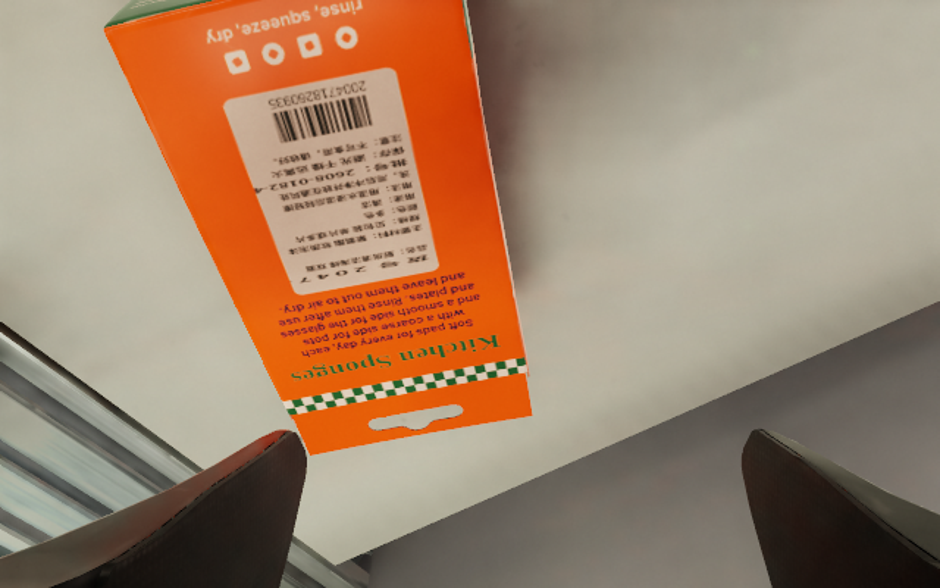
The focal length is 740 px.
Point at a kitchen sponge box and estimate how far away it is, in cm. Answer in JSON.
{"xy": [309, 210], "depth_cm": 17.0}
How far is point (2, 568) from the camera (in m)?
0.081
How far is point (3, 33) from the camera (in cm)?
18.4
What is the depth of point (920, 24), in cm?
20.1
